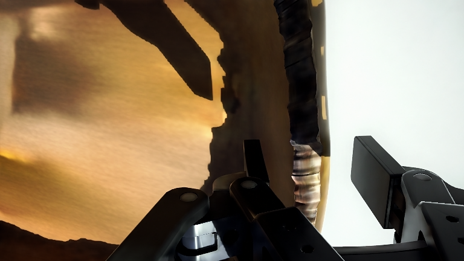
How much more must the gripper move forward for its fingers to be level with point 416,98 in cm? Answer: About 1.4 cm.
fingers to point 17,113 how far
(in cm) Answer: About 19.5 cm.
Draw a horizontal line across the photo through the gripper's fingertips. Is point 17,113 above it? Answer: Yes.
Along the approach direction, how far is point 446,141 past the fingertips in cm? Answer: About 0.8 cm.
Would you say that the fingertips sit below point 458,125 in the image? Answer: Yes.
